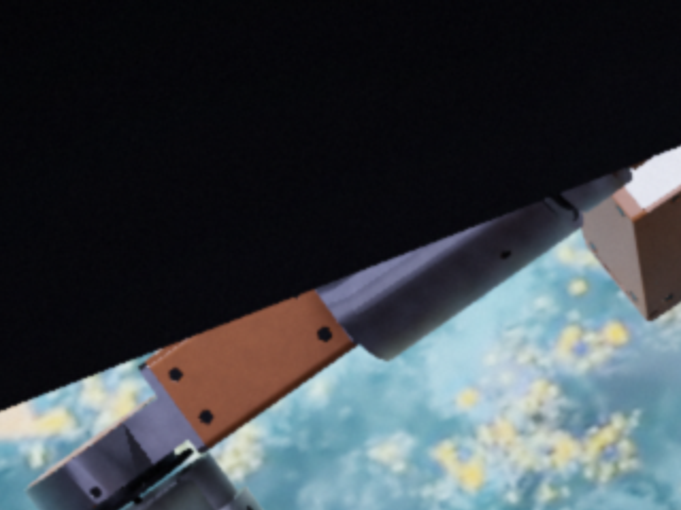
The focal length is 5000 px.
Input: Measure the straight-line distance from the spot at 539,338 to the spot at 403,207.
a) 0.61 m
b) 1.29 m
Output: a
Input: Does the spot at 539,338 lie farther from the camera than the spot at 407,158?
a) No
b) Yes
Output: b
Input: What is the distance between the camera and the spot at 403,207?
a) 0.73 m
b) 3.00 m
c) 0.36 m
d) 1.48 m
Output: d
